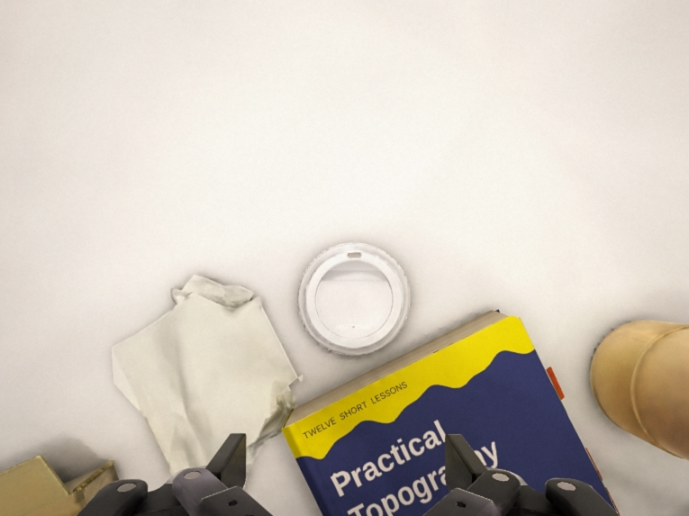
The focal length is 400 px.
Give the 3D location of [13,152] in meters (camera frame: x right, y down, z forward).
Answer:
(-0.272, -0.087, 0.331)

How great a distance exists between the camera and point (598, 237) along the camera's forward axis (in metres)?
0.336

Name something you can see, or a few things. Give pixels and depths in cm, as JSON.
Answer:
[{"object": "white crumpled napkin", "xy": [190, 371], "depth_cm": 31.2}, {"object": "white cup lid", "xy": [359, 313], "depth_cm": 31.1}]

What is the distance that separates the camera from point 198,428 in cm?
31.3

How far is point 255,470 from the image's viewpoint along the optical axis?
0.320m

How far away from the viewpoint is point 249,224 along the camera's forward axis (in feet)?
1.087

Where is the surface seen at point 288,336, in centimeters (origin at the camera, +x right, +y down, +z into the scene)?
(-4.5, 6.4, 32.7)

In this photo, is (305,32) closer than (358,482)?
No

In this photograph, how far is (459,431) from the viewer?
11.08 inches

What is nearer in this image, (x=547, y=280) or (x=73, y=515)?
(x=73, y=515)

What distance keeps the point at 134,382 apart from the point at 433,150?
30.6cm

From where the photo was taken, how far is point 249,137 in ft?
1.101

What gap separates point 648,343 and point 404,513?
8.17 inches

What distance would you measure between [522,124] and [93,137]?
35.9cm

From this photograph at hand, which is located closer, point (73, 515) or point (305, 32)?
point (73, 515)

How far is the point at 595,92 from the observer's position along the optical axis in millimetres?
343

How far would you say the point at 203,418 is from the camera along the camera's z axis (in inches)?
12.22

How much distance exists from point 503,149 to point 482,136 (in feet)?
0.069
